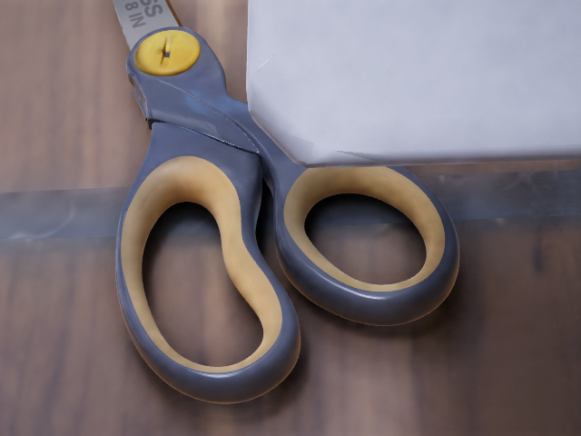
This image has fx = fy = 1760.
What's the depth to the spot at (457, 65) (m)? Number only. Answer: 0.256
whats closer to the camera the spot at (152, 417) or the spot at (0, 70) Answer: spot at (152, 417)
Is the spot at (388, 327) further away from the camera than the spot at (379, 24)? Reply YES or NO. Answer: YES
